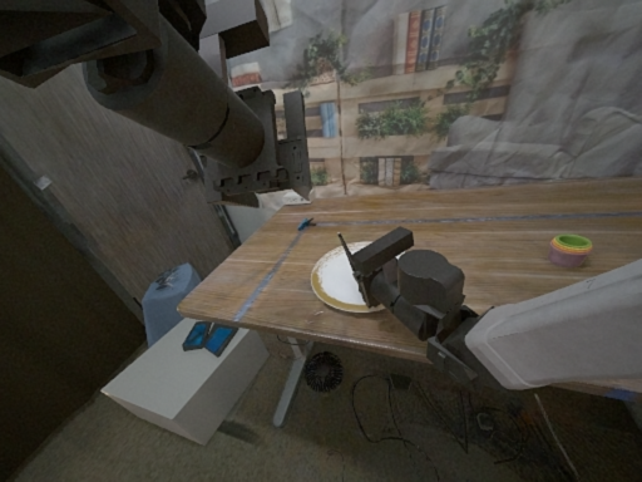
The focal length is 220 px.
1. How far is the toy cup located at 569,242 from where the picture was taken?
About 470 millimeters
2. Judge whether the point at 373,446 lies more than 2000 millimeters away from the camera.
No
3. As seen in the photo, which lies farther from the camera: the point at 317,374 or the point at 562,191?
The point at 317,374
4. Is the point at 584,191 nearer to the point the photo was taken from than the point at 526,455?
Yes
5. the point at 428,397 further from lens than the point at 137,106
Yes
